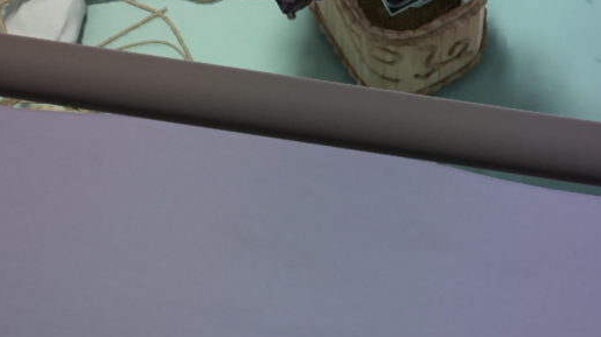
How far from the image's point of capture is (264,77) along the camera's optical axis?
20.96 inches

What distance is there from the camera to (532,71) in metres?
1.222

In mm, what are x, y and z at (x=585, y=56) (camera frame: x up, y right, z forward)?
(71, 181, 1224)

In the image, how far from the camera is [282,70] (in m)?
1.229

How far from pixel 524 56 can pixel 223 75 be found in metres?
0.714

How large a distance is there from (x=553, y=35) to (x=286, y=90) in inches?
28.40

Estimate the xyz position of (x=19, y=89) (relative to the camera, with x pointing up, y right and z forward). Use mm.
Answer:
(22, -78, 537)

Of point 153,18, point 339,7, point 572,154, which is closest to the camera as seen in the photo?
point 572,154

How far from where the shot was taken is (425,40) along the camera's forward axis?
3.684ft

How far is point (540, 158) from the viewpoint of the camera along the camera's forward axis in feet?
1.716

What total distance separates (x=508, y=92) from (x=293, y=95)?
27.70 inches

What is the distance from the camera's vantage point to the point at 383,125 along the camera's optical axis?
52.6 cm

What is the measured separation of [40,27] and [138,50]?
64mm

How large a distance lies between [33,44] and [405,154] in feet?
0.353

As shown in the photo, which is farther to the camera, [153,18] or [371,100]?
[153,18]

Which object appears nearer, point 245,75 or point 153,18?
point 245,75

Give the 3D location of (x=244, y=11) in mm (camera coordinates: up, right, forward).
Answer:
(101, -36, 1241)

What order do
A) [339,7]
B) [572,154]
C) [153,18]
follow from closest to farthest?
1. [572,154]
2. [339,7]
3. [153,18]

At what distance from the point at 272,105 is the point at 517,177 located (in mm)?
690

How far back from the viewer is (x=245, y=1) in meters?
1.243

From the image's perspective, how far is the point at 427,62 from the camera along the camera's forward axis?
116.3cm

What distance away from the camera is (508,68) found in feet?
4.014
